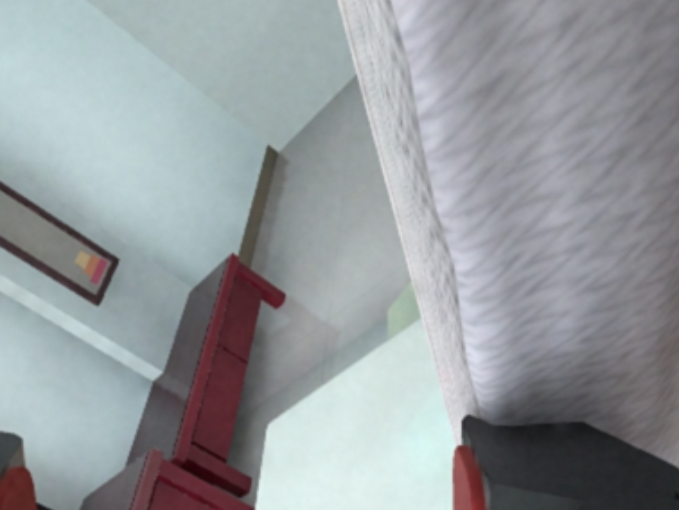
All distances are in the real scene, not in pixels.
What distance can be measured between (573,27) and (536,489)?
2.87 inches

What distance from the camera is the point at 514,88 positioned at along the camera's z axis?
0.107 m

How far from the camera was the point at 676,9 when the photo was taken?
10.4cm

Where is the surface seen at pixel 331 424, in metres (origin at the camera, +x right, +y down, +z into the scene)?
(-0.013, 0.259, 1.077)

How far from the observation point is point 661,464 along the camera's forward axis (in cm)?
13.3

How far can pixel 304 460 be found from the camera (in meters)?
1.072

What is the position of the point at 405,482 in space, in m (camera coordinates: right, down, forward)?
(0.080, 0.279, 0.868)

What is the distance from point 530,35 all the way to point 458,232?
34 mm

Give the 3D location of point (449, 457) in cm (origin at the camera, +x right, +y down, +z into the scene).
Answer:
(12.8, 23.7, 83.5)

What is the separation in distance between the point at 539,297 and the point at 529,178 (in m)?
0.026

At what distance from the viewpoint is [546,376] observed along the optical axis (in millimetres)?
149

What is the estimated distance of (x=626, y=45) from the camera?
0.105 meters

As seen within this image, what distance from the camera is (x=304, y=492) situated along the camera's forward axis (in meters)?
1.019

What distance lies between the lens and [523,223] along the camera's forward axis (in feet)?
0.403

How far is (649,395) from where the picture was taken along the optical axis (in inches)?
6.20

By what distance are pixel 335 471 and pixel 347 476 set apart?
35mm

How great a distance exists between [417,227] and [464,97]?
34 millimetres
